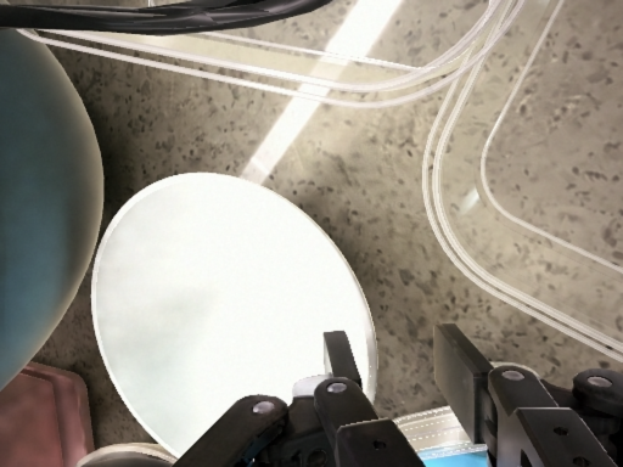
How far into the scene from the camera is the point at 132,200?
18.9cm

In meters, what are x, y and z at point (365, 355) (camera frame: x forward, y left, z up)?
(0.169, -0.019, -0.043)

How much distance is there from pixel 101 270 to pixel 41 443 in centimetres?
18.2

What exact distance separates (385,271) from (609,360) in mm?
95

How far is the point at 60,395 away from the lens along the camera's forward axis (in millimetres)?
323

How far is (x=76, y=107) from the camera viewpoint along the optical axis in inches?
8.73

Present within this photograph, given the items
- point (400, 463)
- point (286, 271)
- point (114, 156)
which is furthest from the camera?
point (114, 156)

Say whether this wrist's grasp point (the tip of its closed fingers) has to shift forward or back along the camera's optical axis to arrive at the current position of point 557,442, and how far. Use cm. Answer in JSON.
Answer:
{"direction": "back", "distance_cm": 7.9}

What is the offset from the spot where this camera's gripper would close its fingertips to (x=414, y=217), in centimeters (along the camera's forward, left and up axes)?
(4.3, -1.8, 4.9)

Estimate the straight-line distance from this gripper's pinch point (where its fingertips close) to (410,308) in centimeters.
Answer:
5.6

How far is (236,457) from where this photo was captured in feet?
0.31

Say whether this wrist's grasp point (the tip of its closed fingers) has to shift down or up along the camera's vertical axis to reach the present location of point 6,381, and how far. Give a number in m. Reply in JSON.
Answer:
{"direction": "down", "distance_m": 0.021}

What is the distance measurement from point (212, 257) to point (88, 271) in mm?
109

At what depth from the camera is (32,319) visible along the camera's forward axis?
0.19 m

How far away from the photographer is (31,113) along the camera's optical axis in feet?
0.59

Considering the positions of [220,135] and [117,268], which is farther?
[220,135]

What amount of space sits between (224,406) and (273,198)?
11.4 cm

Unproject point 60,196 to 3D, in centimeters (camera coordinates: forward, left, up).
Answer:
(19.2, 10.0, 1.5)

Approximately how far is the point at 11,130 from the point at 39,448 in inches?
9.32

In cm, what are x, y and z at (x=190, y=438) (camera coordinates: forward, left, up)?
(21.4, 5.4, -9.1)

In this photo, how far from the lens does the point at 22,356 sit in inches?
7.99

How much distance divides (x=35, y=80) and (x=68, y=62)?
3.58 inches

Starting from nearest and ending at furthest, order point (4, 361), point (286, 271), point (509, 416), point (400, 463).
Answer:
point (400, 463), point (509, 416), point (4, 361), point (286, 271)

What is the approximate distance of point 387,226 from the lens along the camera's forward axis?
0.22 meters

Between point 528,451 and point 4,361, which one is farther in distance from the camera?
point 4,361

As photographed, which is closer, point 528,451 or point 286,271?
point 528,451

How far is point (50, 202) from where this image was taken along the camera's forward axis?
186 mm
